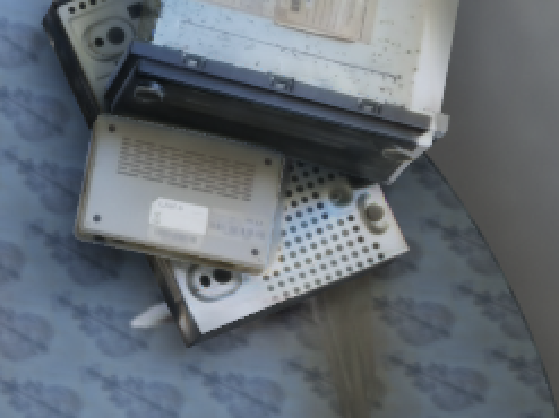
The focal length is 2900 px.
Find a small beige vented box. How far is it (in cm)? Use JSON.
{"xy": [145, 209], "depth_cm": 188.7}
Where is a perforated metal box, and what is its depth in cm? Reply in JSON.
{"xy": [313, 218], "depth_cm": 192.3}
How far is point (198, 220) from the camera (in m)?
1.888
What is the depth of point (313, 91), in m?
1.843
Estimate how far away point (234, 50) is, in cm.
184.8
